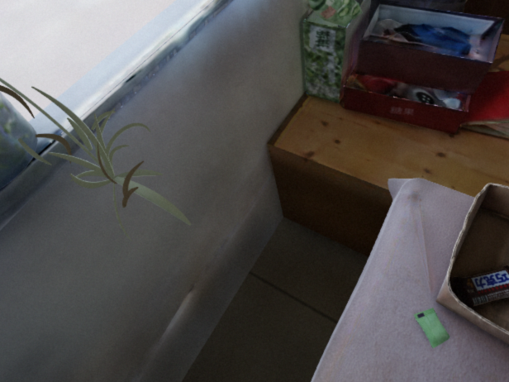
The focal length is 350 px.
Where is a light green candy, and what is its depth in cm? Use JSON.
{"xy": [435, 328], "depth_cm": 43.0}
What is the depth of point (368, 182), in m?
0.865
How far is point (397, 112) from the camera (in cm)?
93.9
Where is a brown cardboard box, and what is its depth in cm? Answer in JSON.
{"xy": [489, 229], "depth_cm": 49.2}
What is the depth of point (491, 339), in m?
0.421
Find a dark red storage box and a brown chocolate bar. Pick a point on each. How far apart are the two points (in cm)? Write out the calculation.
Dark red storage box: at (391, 78), depth: about 94.2 cm
Brown chocolate bar: at (473, 290), depth: about 43.3 cm
Difference in the image plane: about 37.6 cm
Depth difference = 94.2 - 43.3 = 50.9 cm
Straight-line distance = sqrt(difference in the image plane^2 + depth difference^2) = sqrt(37.6^2 + 50.9^2) = 63.3 cm
